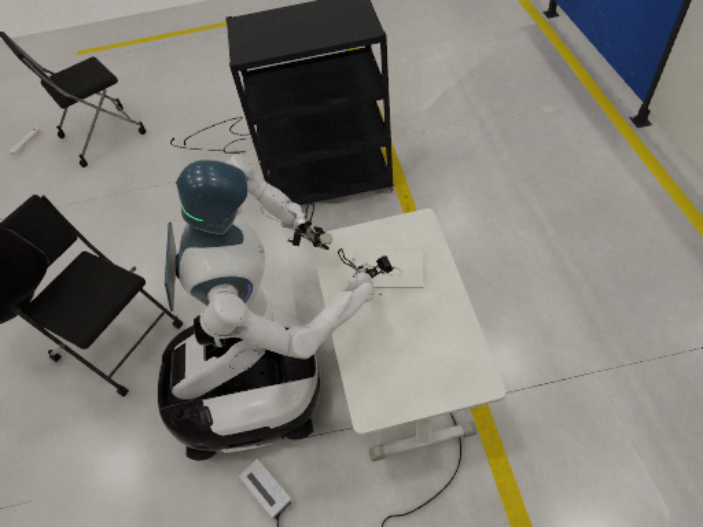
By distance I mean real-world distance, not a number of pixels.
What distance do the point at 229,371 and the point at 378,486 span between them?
2.804 ft

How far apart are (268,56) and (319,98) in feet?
1.45

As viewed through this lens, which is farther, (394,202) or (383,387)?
(394,202)

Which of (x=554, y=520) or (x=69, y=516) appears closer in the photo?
(x=554, y=520)

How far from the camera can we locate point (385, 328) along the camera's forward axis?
7.138 ft

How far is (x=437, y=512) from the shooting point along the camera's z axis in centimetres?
229.5

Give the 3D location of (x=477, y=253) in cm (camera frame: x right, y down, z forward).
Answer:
(74.2, -6.1, 313.3)

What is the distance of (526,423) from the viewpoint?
8.175ft

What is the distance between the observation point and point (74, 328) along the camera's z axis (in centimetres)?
247.2

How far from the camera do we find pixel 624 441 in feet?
7.87

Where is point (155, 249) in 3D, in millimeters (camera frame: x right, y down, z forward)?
(-1259, -93, 3411)

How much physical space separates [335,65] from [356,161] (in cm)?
68.2

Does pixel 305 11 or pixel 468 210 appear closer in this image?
pixel 305 11

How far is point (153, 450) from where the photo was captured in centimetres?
259.1

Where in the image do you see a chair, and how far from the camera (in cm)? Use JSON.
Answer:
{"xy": [99, 286], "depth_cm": 261.5}

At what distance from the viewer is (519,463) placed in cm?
238.6

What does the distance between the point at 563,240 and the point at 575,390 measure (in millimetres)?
949

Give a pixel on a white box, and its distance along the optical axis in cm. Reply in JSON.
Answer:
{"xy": [267, 490], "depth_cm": 235.9}

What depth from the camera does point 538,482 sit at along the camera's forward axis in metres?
2.33
